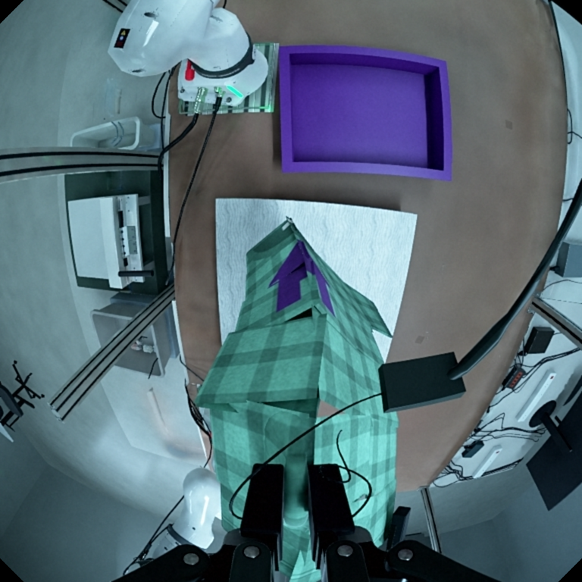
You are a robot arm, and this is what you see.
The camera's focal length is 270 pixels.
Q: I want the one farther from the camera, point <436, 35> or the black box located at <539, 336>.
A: the black box located at <539, 336>
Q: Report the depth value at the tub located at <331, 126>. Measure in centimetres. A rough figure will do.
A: roughly 55 cm
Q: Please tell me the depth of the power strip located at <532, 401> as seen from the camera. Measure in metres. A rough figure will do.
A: roughly 0.83 m
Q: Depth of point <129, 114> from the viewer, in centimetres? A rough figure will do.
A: roughly 116 cm
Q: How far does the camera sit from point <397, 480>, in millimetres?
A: roughly 1085 mm
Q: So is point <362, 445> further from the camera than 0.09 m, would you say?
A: yes
